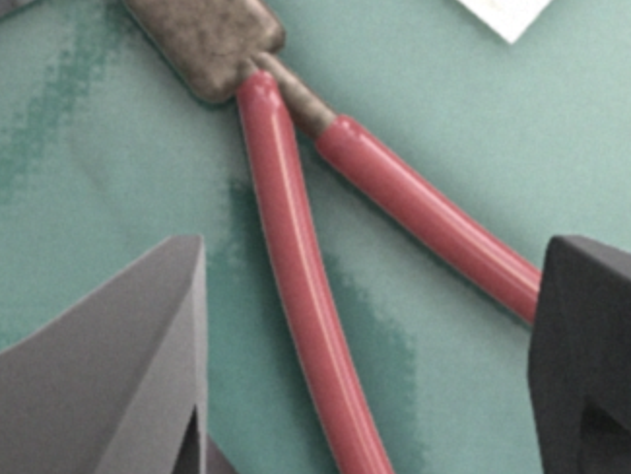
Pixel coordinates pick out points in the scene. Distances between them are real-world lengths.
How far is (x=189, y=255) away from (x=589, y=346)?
1.14 inches

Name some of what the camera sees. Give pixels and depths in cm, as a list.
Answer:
- red handled pliers (228,35): 18.4 cm

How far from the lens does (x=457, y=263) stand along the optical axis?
0.188m

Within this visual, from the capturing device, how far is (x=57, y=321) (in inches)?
2.27

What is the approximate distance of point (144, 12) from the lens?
7.27 inches

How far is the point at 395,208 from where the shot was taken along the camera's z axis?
0.615 feet

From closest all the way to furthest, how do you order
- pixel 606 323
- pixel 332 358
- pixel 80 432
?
pixel 80 432, pixel 606 323, pixel 332 358

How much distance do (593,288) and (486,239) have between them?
0.365 ft

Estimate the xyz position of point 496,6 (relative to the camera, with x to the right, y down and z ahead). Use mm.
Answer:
(32, -41, 195)

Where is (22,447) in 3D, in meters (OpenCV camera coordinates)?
(-0.011, 0.008, 0.039)

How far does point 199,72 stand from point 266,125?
15 millimetres

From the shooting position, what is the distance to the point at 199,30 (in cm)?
18.4

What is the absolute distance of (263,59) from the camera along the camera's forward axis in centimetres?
18.6

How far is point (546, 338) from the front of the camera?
8.9cm

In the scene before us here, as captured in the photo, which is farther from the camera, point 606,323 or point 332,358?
point 332,358

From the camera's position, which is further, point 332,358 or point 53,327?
point 332,358

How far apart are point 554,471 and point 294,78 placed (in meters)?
0.113

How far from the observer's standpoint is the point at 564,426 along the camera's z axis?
0.084 metres
